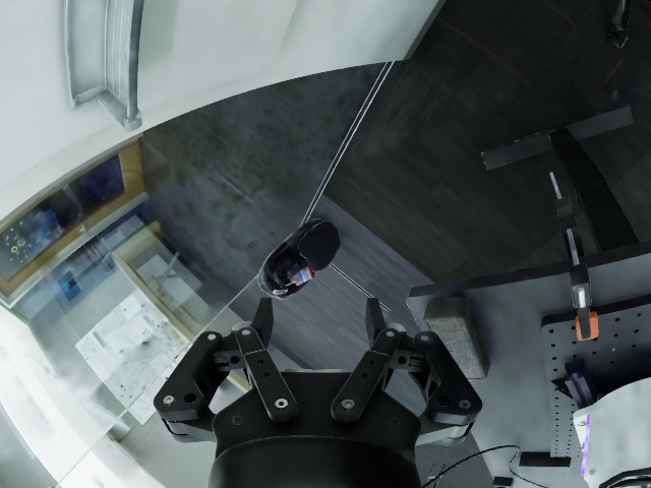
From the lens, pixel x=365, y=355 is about 12.7 cm away.
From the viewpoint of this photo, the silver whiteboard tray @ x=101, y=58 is 14.5 cm away.
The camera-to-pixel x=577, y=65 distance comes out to 60.9 cm.
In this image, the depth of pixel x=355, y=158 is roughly 137.6 cm.
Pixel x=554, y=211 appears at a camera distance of 96.7 cm.
